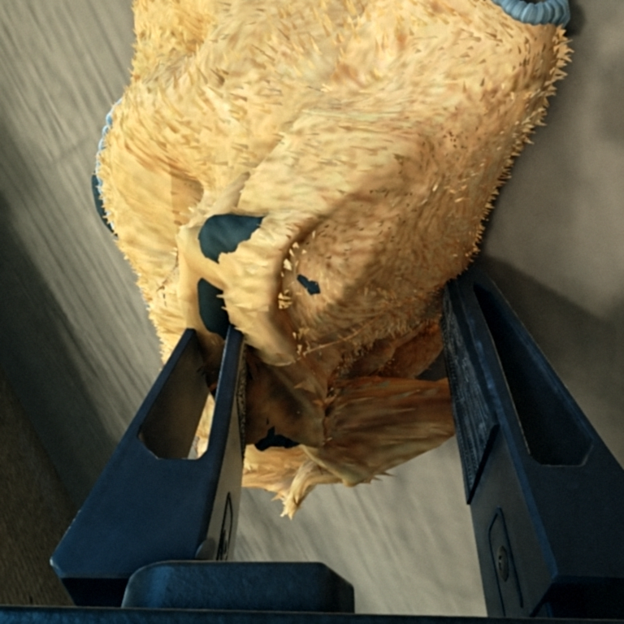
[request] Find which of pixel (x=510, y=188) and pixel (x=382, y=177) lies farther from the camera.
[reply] pixel (x=510, y=188)
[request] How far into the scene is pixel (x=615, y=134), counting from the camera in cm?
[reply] 9.9 centimeters
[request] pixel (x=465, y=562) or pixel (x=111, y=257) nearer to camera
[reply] pixel (x=465, y=562)
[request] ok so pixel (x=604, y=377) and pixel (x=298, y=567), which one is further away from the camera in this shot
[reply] pixel (x=604, y=377)
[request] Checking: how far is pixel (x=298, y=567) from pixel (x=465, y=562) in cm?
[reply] 15.8 centimeters
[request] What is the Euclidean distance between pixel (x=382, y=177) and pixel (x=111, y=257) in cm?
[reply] 20.1 centimeters
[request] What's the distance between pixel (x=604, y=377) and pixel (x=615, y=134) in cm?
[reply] 5.2 centimeters
